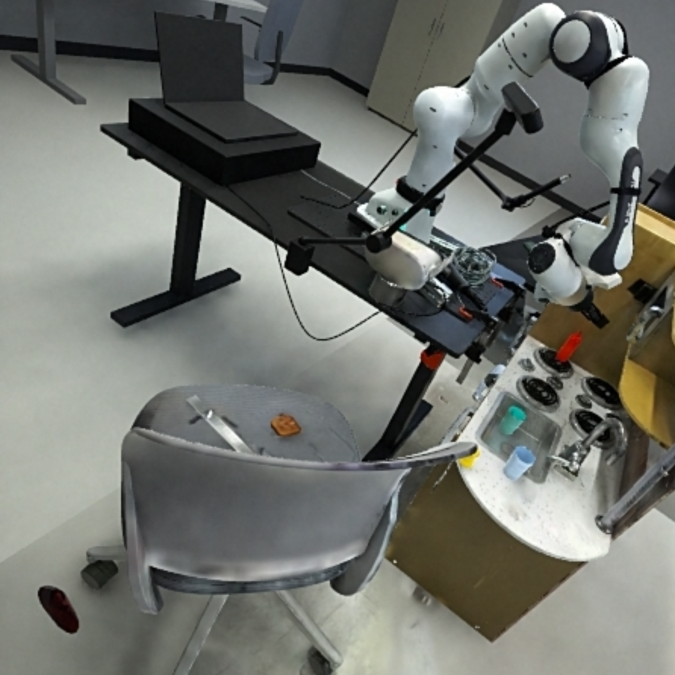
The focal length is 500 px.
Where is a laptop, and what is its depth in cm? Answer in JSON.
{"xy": [199, 53], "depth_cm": 148.4}
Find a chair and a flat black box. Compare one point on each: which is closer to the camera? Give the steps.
Chair: at (288, 489), depth ~ 72.5 cm
Flat black box: at (188, 149), depth ~ 138.4 cm
Compare the depths: 72.5 < 138.4
Closer: chair
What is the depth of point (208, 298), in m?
2.097
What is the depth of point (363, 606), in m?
1.352
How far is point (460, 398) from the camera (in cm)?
218.5
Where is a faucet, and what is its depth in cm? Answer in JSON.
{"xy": [624, 435], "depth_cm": 105.7}
